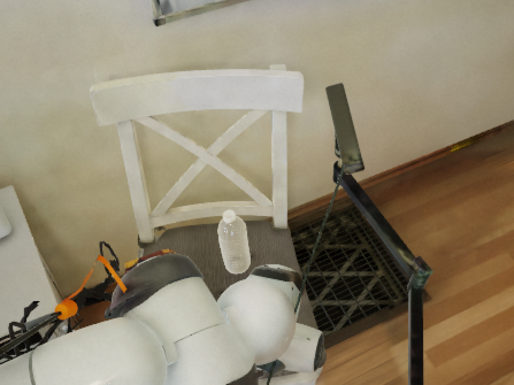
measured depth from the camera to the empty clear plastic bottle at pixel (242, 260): 1.5 metres
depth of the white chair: 1.3 metres
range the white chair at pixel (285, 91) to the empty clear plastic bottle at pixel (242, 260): 0.4 metres
